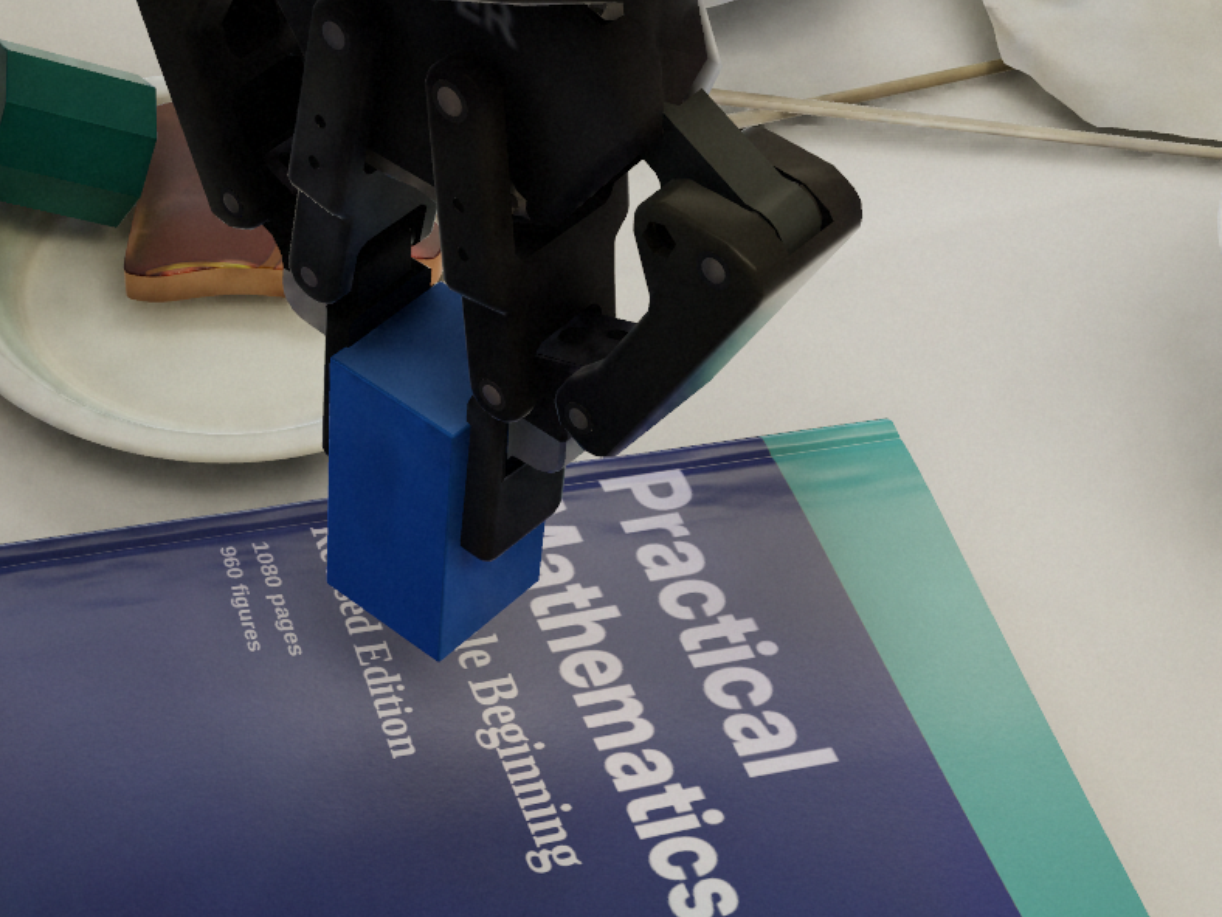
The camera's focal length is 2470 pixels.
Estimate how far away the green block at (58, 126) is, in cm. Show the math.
Physical size ≈ 3.9 cm
Opposite edges: (37, 209), (76, 59)
Apparent size = √((76 − 37)² + (209 − 59)²) = 155 px
Depth = focal length × physical size / apparent size = 2470 × 3.9 / 155 = 62.1 cm
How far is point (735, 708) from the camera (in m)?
0.488
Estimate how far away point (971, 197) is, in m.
0.674
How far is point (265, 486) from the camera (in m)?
0.585
